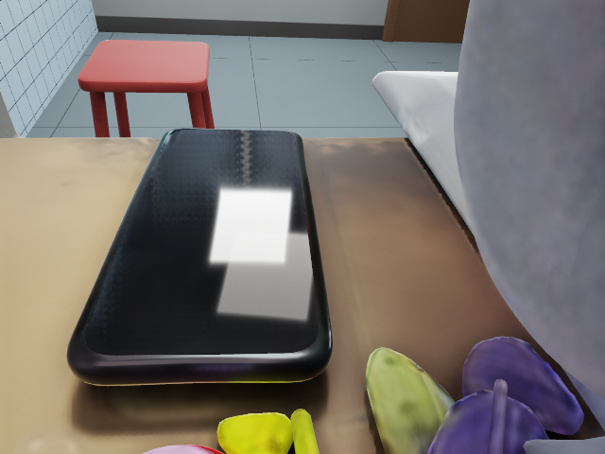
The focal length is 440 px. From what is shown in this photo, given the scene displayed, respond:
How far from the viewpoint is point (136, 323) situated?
137mm

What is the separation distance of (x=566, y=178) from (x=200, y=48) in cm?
129.6

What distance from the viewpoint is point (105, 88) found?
3.401 feet

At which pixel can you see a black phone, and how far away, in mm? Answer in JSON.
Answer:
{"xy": [199, 200], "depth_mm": 198}

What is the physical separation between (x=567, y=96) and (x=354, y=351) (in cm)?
11.1

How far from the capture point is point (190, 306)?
0.145m

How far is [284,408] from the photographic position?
0.141m

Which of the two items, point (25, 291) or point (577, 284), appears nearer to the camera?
point (577, 284)

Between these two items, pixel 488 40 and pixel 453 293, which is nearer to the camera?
pixel 488 40

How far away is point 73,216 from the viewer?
206 mm

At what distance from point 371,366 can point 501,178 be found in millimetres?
75

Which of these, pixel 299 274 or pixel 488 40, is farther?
pixel 299 274

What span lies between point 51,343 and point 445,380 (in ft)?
0.448

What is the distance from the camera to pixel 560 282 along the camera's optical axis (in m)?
0.094

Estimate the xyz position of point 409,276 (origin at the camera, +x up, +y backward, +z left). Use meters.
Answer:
(-0.021, -0.190, -0.046)

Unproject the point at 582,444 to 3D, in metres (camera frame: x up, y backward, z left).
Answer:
(-0.042, -0.085, -0.054)

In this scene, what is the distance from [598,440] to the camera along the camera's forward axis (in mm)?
85

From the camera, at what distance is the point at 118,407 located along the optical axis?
0.138 meters
